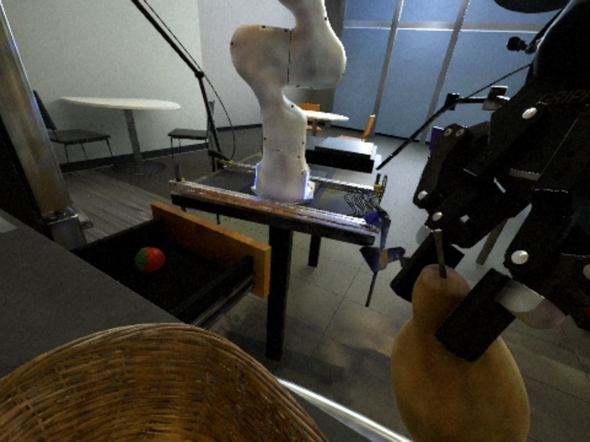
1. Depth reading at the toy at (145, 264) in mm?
462 millimeters.
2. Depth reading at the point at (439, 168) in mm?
138 millimeters.
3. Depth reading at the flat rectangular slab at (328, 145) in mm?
1102 millimeters.
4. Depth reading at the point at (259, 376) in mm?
142 millimeters.
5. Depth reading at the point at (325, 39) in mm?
502 millimeters.
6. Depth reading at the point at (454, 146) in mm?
137 millimeters.
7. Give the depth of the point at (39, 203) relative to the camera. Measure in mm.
664 millimeters.
